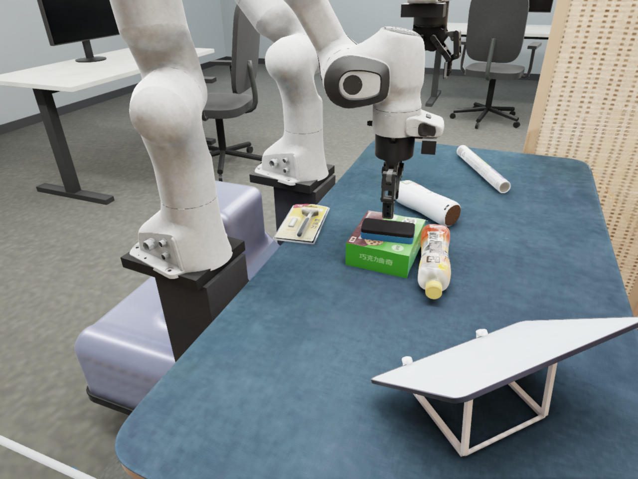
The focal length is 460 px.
Input: What's the distance from my viewpoint to the packaged razor at (298, 231)? Round it.
Output: 42 inches
Input: What's the distance from my viewpoint to the surface at (414, 151)? Round it.
Output: 62 inches
Input: What's the distance from my viewpoint to the stand at (464, 441)? Round it.
Output: 23 inches
Input: What's the distance from my viewpoint to the white bottle at (429, 204)? Round it.
Output: 44 inches
Input: What's the distance from my viewpoint to the surface at (619, 121)? Round it.
Output: 57 inches
